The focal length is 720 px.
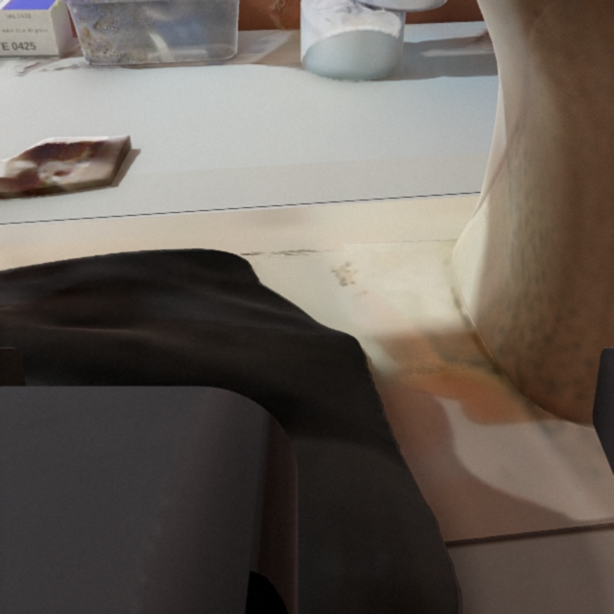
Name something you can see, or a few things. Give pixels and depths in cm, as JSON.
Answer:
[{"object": "clear plastic tub", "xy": [154, 19], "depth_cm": 44.6}, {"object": "brown white scrap", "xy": [47, 155], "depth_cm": 34.9}, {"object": "white roll", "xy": [362, 53], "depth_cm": 43.3}]

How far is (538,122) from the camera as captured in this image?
19.9 centimetres

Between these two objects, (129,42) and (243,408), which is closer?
(243,408)

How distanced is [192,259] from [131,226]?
0.139ft

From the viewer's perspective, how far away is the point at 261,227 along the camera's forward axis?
0.31 m

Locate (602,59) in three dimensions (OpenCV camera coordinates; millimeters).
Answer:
(67, -56, 162)

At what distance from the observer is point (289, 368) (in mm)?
198

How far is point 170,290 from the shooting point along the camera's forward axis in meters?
0.26

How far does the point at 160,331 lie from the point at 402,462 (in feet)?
0.26

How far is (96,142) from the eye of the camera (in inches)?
14.22

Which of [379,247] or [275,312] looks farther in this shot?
[379,247]

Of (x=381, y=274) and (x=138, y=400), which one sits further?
(x=381, y=274)

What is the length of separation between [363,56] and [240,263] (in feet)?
0.68

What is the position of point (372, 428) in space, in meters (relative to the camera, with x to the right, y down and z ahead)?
(0.017, 0.032, 0.189)

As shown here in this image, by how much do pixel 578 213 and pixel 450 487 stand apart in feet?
0.28

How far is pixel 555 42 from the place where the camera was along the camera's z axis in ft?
0.55

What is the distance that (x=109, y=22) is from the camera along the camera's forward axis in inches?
17.48

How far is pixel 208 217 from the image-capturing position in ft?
1.05
